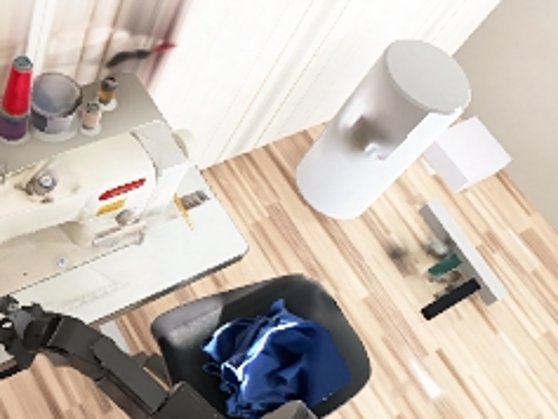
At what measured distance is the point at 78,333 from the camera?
120.6 centimetres

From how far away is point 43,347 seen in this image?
1.204m

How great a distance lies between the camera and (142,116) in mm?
1724

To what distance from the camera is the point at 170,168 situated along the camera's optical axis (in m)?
1.426

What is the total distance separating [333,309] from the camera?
2048mm

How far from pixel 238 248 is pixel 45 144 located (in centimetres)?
48.8

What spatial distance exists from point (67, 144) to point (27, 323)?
0.503 meters

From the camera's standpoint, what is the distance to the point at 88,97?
1.687 meters

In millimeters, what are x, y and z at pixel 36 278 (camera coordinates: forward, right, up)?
(1412, -481, -138)

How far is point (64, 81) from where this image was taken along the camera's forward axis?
1575mm

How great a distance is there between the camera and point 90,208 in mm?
1344

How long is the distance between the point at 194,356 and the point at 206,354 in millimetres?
32

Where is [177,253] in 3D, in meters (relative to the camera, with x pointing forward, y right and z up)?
(1.574, -0.221, -0.094)
